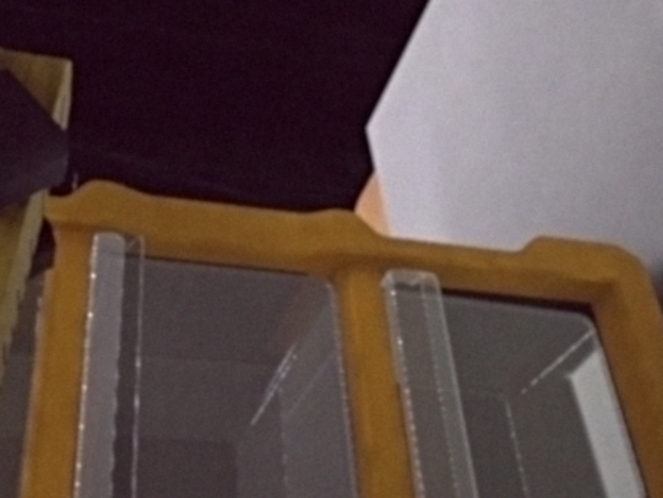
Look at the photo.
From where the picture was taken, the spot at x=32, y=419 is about 0.248 m away.
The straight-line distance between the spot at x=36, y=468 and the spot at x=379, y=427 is 0.099 m.
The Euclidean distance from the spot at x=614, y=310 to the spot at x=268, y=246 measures 0.124 m.
